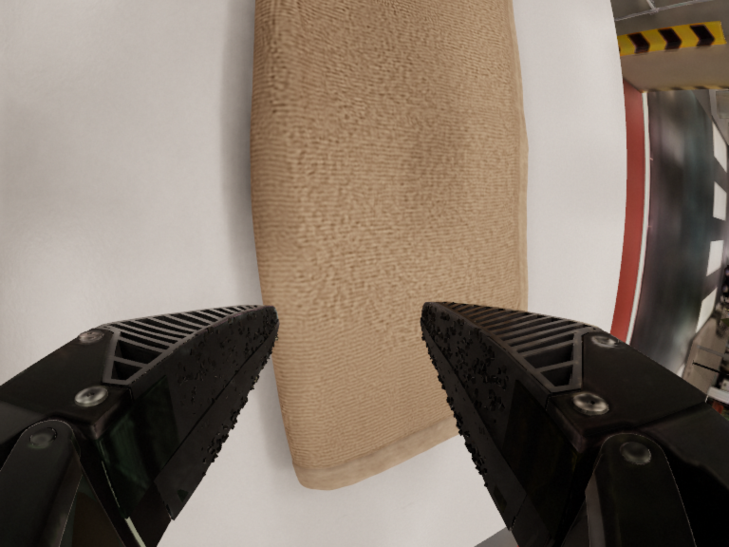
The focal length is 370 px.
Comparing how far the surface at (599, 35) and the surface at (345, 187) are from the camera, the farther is the surface at (599, 35).
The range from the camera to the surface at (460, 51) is 17.3 centimetres.
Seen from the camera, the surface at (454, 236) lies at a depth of 19.1 centimetres.
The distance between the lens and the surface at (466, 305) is 9.3 centimetres.
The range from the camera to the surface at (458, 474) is 25.6 centimetres.
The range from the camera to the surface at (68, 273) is 11.8 centimetres.
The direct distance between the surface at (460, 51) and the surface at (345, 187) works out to 10.7 centimetres.
